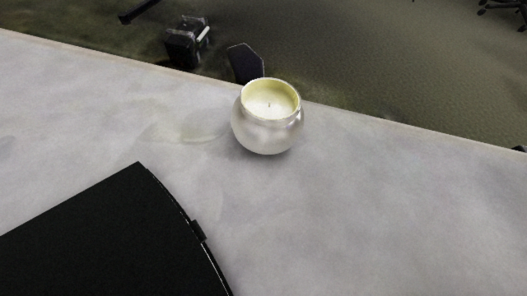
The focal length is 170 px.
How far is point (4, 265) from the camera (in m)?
0.12
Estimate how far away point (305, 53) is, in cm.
114.5
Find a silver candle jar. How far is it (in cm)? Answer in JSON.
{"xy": [258, 128], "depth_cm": 17.3}
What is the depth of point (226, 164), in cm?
20.0
